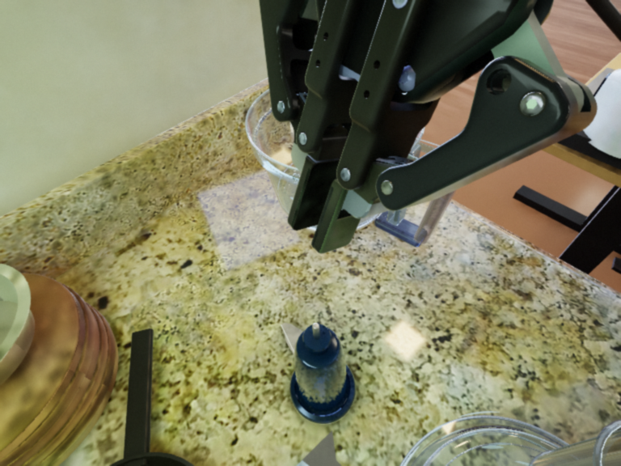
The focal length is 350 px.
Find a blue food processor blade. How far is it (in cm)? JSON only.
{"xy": [316, 360], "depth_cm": 25.7}
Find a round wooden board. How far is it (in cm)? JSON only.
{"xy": [56, 412], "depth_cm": 30.4}
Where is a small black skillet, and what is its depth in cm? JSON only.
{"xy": [137, 396], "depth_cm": 33.3}
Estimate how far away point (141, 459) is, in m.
0.30
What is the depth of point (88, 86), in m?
0.39
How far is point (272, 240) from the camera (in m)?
0.49
